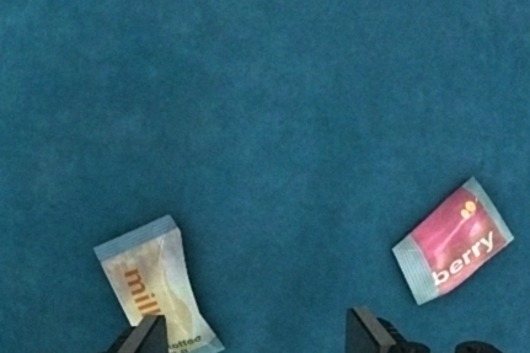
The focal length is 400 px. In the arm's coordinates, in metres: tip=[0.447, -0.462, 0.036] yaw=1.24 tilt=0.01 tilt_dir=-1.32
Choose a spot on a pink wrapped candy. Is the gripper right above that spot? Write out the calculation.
Pink wrapped candy: pixel (460, 235)
Where the gripper would land: (256, 298)
Gap right in the picture ≈ 0.097 m
Gap up in the picture ≈ 0.028 m
Picture right, in the arm's axes = (cos(yaw), sin(yaw)) = (cos(1.24), sin(1.24)) = (0.325, 0.946)
Picture up, in the arm's axes = (-sin(yaw), cos(yaw)) = (-0.946, 0.325)
Move = gap right · picture right + gap up · picture up = 0.097 · (0.325, 0.946) + 0.028 · (-0.946, 0.325) = (0.005, 0.101) m
New position = tip + move = (0.447, -0.462) + (0.005, 0.101) = (0.452, -0.361) m
Distance to move = √(0.005² + 0.101²) = 0.101 m
Lined up (within 0.02 m)? 0.101 ≥ 0.02, so no
